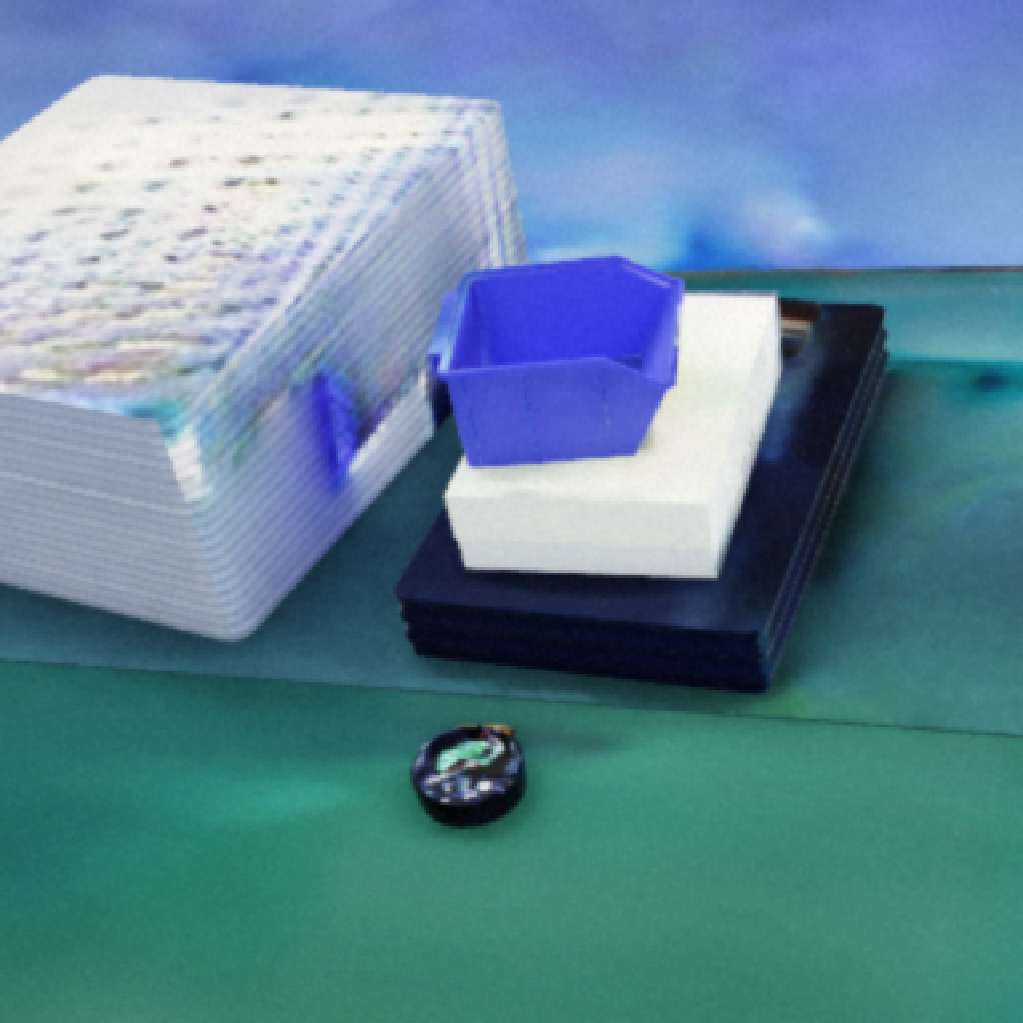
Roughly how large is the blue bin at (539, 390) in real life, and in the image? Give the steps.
Physical size ≈ 12.8 cm
Opposite edges: (431, 371), (678, 351)
Apparent size = √((678 - 431)² + (371 - 351)²) = 248 px
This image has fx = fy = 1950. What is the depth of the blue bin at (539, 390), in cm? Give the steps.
Distance from the camera = focal length × physical size / apparent size = 1950 × 12.8 / 248 = 100.6 cm
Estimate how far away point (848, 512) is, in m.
1.09
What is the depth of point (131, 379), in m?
1.05
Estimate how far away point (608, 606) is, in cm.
100.0
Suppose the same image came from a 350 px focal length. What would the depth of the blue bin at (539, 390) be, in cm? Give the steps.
Distance from the camera = focal length × physical size / apparent size = 350 × 12.8 / 248 = 18.1 cm
